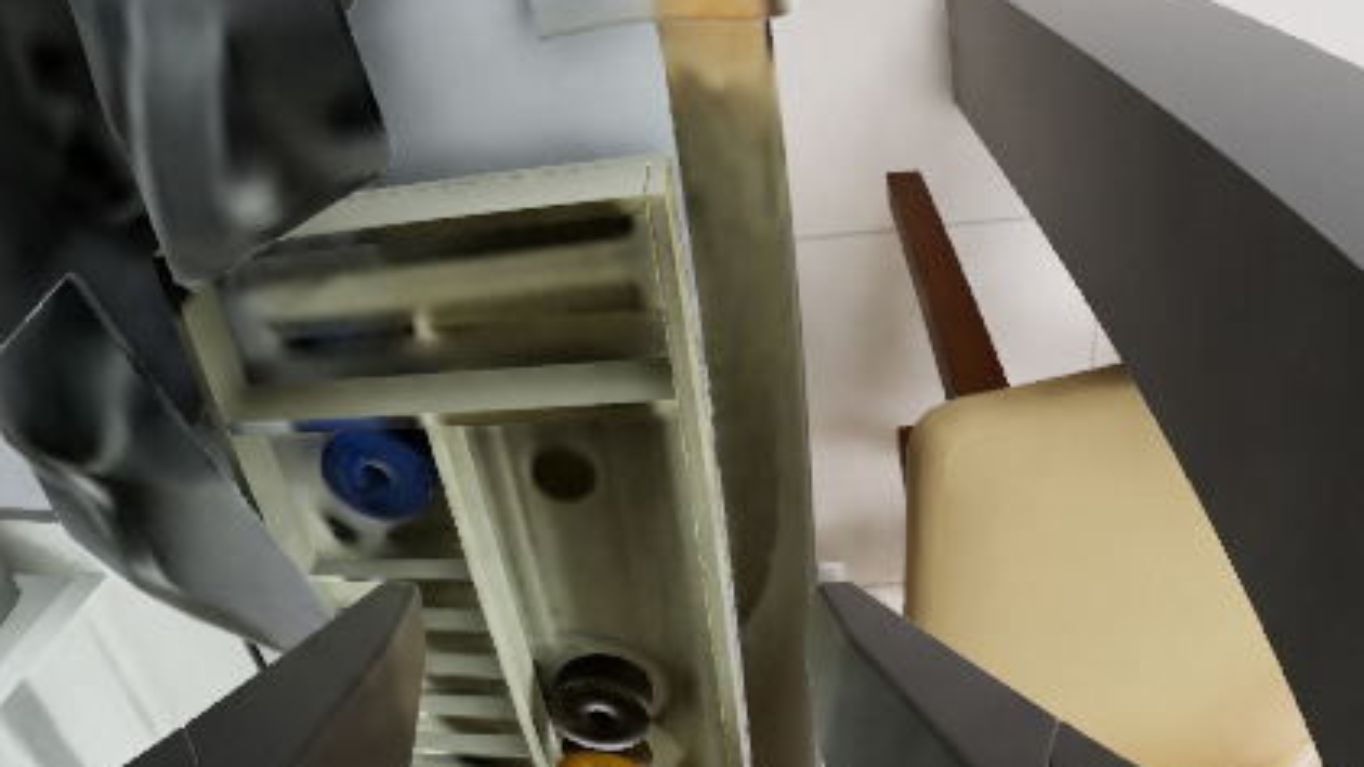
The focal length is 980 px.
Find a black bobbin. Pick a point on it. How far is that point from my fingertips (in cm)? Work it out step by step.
Where the fingertips would meet: pixel (616, 609), depth ≈ 10.3 cm
Black bobbin: pixel (589, 700), depth ≈ 18.7 cm
Ahead = object depth − fingertip depth = 18.7 − 10.3 = 8.4 cm
Right of the fingertips ≈ -0.3 cm
Down from the fingertips ≈ 4.5 cm
Distance = √(ahead² + right² + down²) = √(8.4² + (-0.3)² + 4.5²) = 9.5 cm
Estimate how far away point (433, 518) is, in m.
0.183
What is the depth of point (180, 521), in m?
0.153
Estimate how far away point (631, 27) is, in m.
0.138
